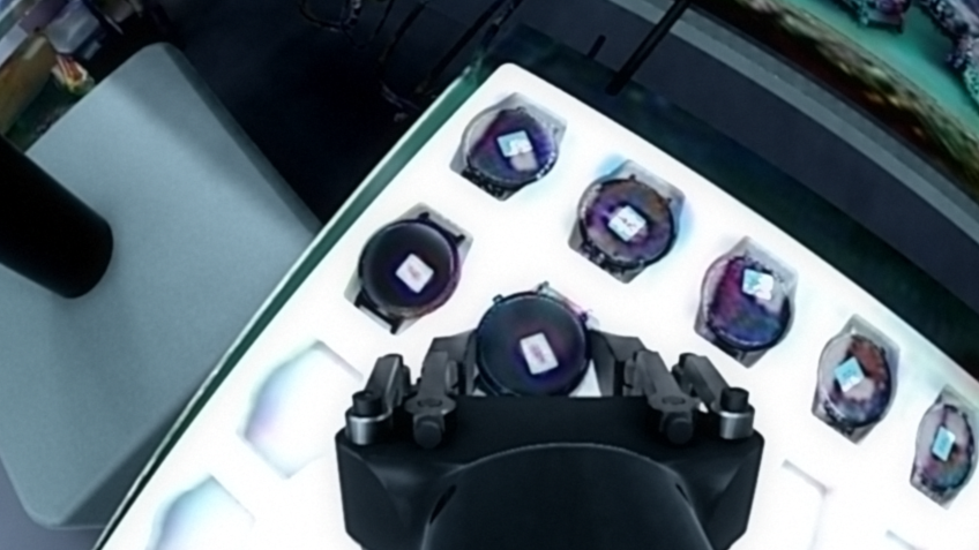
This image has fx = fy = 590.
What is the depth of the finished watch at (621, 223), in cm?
26.8
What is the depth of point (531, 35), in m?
0.361
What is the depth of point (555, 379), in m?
0.221
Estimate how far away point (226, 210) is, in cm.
69.7
